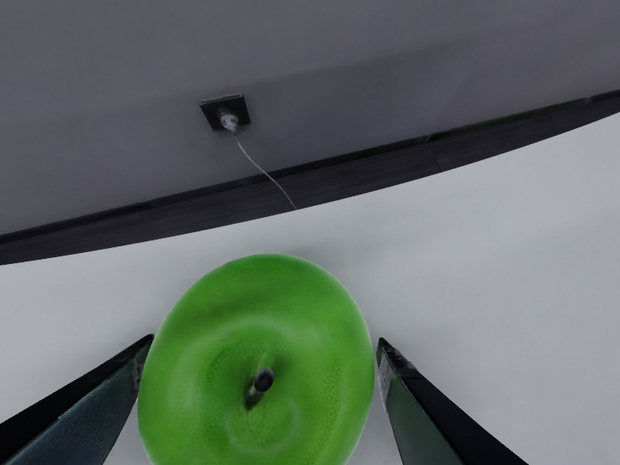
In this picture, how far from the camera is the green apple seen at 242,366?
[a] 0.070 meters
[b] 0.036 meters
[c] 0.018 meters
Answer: a
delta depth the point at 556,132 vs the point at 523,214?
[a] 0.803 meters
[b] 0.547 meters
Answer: a
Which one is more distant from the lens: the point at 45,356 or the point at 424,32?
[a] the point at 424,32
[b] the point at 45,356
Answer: a
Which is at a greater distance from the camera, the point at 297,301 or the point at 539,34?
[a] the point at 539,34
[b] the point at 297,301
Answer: a
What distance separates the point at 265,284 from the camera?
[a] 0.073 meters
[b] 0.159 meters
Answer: a
